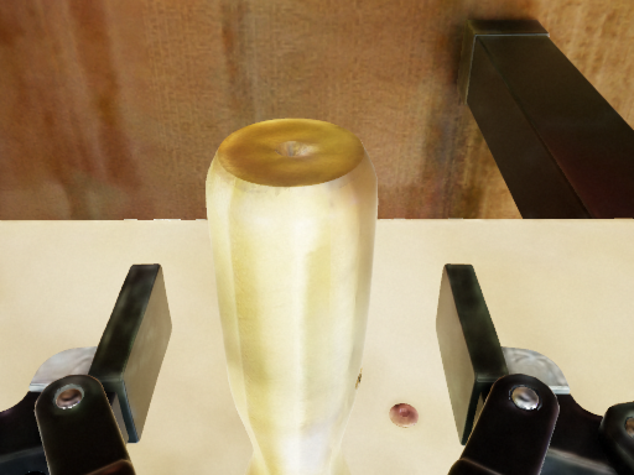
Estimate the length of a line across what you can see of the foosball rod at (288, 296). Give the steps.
Real size ~ 3.3 cm
Edge pixels: (217, 296), (370, 296)
Apparent size = 370 - 217 = 153 px
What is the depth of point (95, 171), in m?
1.058
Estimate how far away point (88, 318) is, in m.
0.362
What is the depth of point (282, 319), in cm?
12.7
